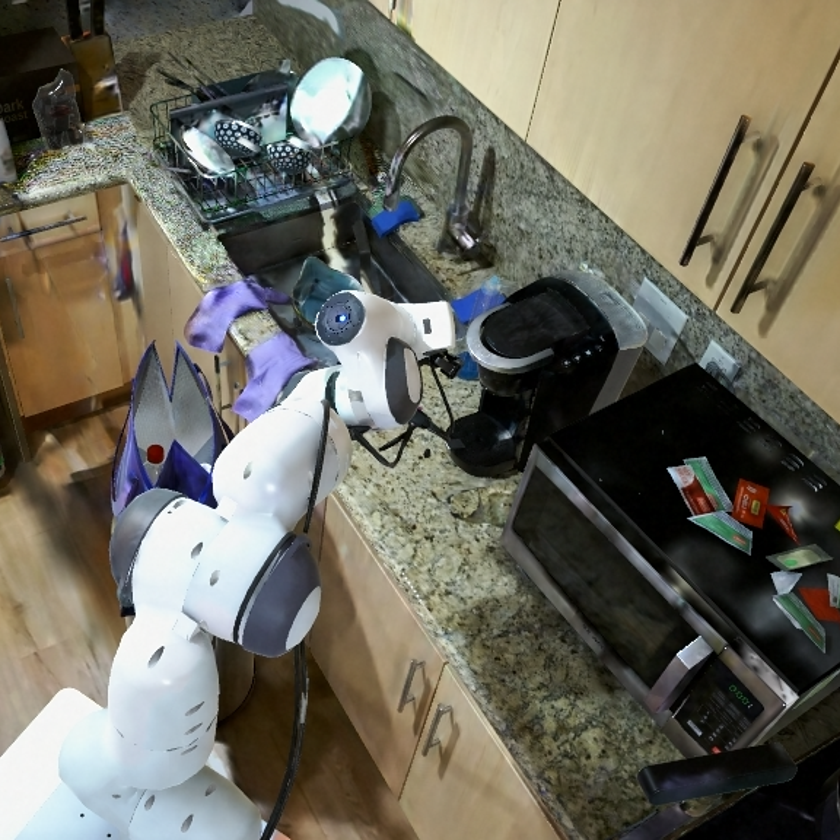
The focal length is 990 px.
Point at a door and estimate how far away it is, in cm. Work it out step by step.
Location: (44, 306)
Opposite edges: (2, 338), (113, 309)
Apparent span = sqrt((113 - 2)**2 + (338 - 309)**2) = 115 px
Physical span ~ 29.9 cm
Depth = focal length * physical span / apparent span = 990 * 29.9 / 115 = 257.4 cm
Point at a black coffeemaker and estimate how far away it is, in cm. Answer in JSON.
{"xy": [528, 369], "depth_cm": 156.1}
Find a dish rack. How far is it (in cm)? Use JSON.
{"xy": [204, 188], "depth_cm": 229.3}
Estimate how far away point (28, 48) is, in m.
2.335
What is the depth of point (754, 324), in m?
1.172
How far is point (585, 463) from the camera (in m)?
1.429
